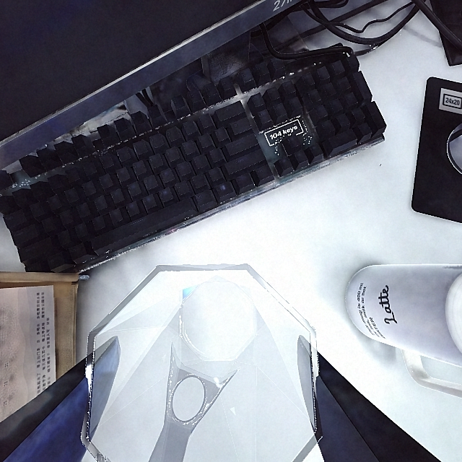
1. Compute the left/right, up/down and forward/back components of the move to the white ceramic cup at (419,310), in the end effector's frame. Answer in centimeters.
It's 14.6 centimetres to the right, 3.2 centimetres down and 6.0 centimetres forward in the gripper's frame.
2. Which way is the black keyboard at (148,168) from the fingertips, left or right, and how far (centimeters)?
My estimate is 7.8 centimetres to the left.
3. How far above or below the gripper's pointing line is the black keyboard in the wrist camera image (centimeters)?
It's 5.6 centimetres up.
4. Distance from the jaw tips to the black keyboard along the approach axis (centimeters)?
18.8 centimetres along the approach axis.
